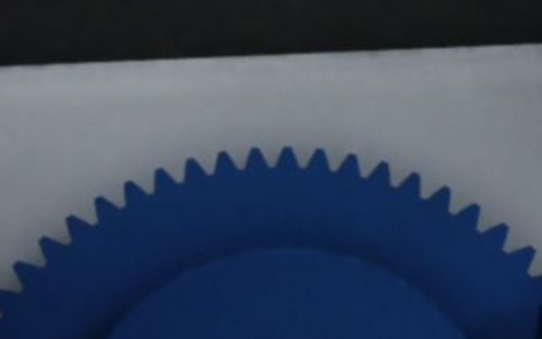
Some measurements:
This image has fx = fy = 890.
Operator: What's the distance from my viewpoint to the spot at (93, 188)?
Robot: About 98 mm.
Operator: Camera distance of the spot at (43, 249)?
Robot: About 84 mm.
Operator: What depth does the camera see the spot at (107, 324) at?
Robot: About 81 mm.
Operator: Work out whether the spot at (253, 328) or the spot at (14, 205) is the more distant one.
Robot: The spot at (14, 205).
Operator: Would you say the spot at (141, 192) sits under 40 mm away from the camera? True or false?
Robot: False.
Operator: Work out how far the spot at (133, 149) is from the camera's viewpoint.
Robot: About 100 mm.
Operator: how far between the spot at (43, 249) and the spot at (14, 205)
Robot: About 15 mm.
